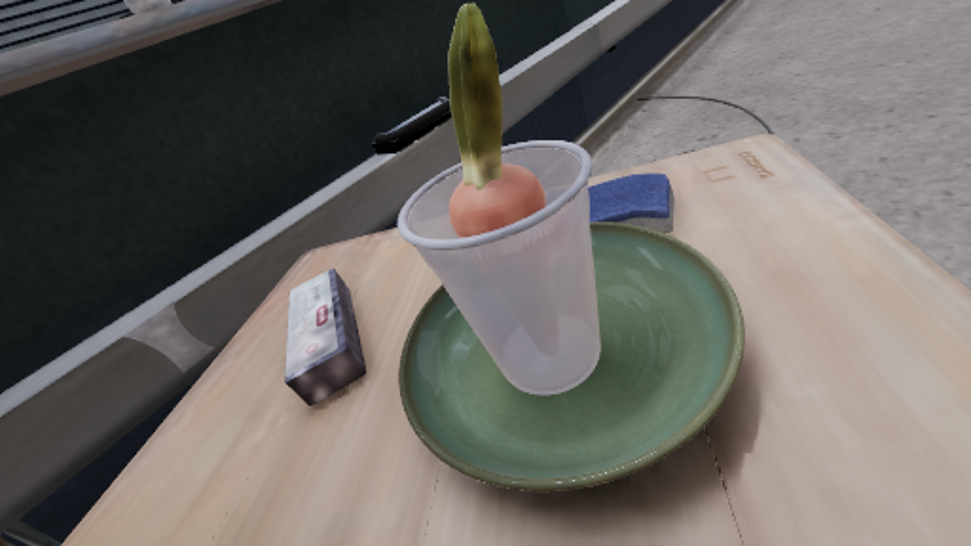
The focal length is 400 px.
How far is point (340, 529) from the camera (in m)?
0.225
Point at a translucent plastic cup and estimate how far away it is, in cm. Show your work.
Pixel: (537, 328)
Opposite edges: (435, 272), (593, 264)
Size in pixels = √((593 - 435)² + (272 - 264)²) = 158 px
True size ≈ 7.7 cm
Distance from the camera = focal length · true size / size in pixels = 400 · 7.7 / 158 = 19.5 cm
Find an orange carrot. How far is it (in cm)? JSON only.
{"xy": [497, 186], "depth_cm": 15.7}
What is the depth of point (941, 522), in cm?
14.7
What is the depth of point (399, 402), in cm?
28.4
